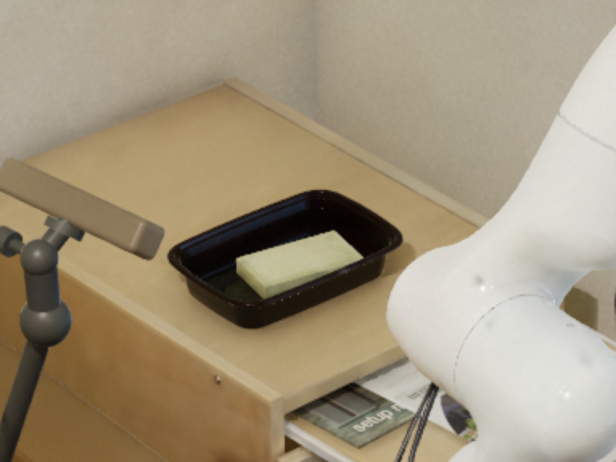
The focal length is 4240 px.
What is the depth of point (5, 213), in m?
4.443
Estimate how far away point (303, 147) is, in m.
4.552
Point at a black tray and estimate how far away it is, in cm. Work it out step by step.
Location: (309, 216)
Edges: (193, 296), (382, 217)
Apparent size = √((382 − 193)² + (296 − 217)²) = 205 px
Actual size ≈ 21.9 cm
Distance = focal length × actual size ÷ apparent size = 4240 × 21.9 ÷ 205 = 453.0 cm
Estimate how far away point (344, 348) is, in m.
4.215
